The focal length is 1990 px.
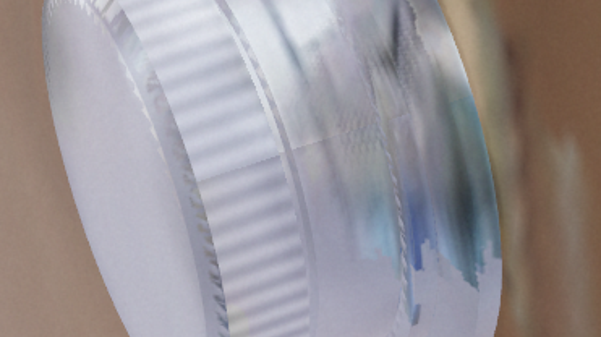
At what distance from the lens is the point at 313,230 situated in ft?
0.78

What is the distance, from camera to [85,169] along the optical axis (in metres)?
0.27

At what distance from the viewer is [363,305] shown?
246 mm

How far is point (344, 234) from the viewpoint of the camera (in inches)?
9.38

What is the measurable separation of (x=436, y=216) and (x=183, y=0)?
39 millimetres

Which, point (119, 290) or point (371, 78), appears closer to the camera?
point (371, 78)

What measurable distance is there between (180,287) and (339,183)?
0.92 inches

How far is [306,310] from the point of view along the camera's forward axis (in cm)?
23.8

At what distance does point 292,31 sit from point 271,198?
0.02 meters

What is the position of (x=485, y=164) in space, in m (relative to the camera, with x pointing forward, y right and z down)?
(0.233, 0.021, 0.000)

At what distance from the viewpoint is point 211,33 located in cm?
23.3

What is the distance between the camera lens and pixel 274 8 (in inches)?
9.43

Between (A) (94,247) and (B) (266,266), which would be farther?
(A) (94,247)

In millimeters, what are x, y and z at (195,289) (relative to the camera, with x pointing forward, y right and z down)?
(235, -12, 14)

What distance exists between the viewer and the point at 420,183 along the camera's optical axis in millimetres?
236

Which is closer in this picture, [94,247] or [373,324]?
[373,324]

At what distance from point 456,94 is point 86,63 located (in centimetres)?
4.9
